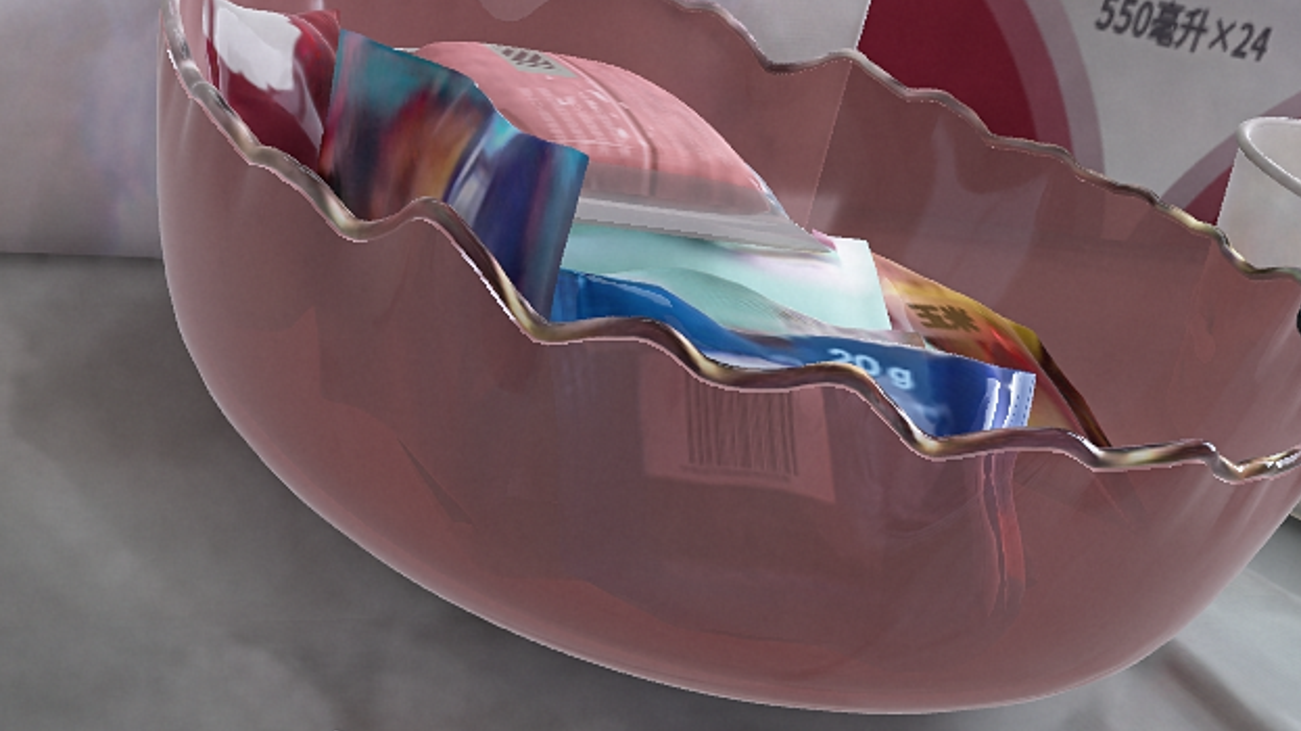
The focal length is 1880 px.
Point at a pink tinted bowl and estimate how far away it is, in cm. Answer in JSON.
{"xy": [727, 506], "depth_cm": 25.6}
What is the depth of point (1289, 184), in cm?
45.1
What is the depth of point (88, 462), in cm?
32.7
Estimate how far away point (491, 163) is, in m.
0.28
